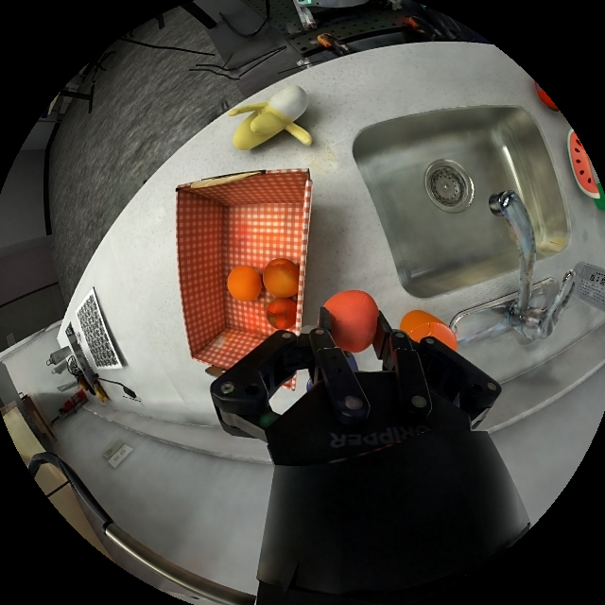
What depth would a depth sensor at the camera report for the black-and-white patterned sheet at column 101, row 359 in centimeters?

64.8 cm

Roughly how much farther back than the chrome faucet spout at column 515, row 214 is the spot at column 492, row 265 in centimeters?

20.4 cm

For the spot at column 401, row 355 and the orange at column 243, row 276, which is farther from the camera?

the orange at column 243, row 276

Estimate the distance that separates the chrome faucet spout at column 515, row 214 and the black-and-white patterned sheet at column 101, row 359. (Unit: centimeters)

120.1 cm

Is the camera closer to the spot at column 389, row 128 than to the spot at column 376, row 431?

no

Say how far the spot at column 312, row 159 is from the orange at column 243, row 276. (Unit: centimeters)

19.6 cm

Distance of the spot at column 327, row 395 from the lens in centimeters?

8.2 cm

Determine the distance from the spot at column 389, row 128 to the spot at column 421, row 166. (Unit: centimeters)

14.2 cm

